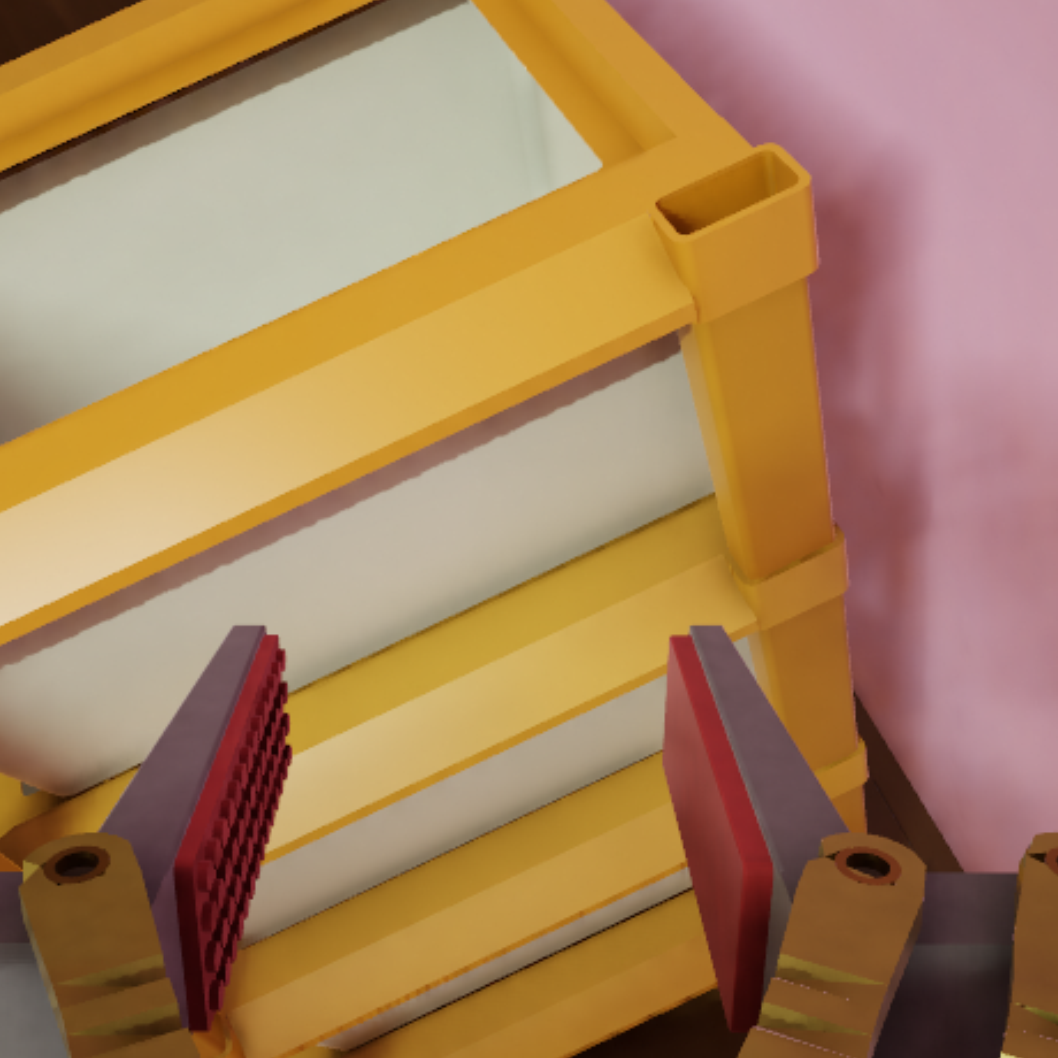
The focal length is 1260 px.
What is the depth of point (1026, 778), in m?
0.51
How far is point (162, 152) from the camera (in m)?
0.50
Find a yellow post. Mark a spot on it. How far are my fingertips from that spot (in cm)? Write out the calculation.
Where the fingertips would meet: at (478, 694), depth ≈ 18.4 cm
Yellow post: at (755, 454), depth ≈ 36.7 cm
Ahead = object depth - fingertip depth = 36.7 - 18.4 = 18.3 cm
Right of the fingertips ≈ 8.0 cm
Down from the fingertips ≈ -4.7 cm
Total distance = √(ahead² + right² + down²) = √(18.3² + 8.0² + (-4.7)²) = 20.5 cm
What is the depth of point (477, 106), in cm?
52.8
